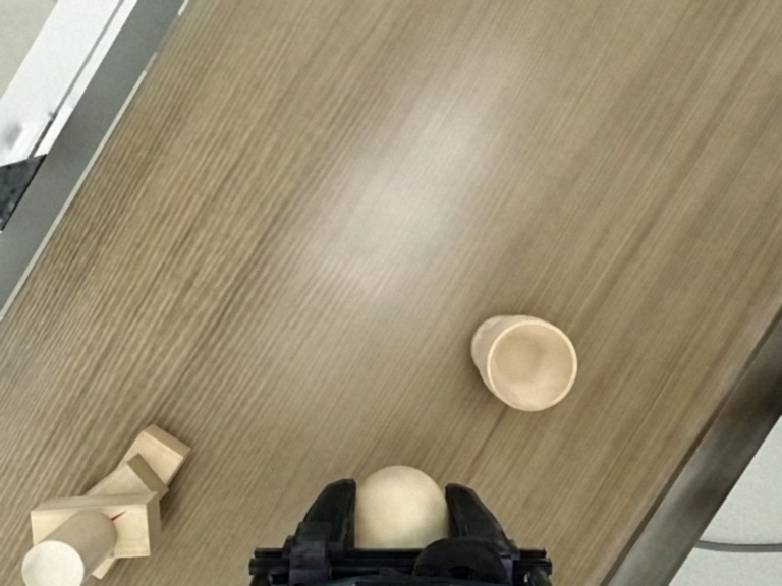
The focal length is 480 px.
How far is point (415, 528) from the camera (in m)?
0.176
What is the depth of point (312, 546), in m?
0.154
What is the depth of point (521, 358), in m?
0.270
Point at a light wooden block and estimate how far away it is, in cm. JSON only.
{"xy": [135, 524], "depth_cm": 25.7}
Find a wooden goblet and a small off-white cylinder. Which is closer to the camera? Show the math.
Wooden goblet: pixel (509, 353), depth ≈ 27.0 cm
Small off-white cylinder: pixel (51, 568), depth ≈ 22.6 cm
Depths: 22.6 < 27.0
Answer: small off-white cylinder
